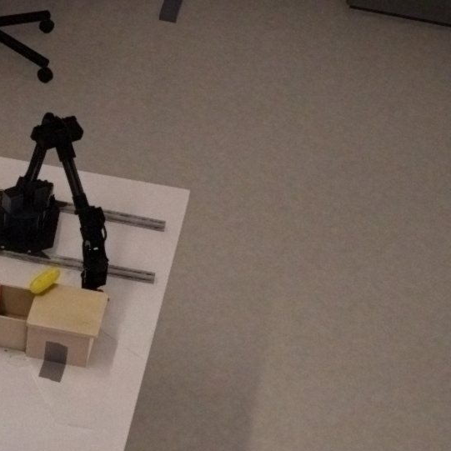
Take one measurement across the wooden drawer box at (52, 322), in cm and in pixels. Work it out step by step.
True size: about 15.8 cm
Edge pixels: (27, 317), (99, 331)
Size in the image = sqrt((99 - 27)^2 + (331 - 317)^2) = 73 px
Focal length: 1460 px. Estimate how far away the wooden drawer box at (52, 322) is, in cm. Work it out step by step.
Depth = focal length * true size / size in the image = 1460 * 15.8 / 73 = 316.0 cm
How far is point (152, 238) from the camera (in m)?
3.601
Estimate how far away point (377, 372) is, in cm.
439.4
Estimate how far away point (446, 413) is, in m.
4.284
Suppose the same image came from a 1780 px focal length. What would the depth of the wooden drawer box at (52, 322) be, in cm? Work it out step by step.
Depth = focal length * true size / size in the image = 1780 * 15.8 / 73 = 385.3 cm
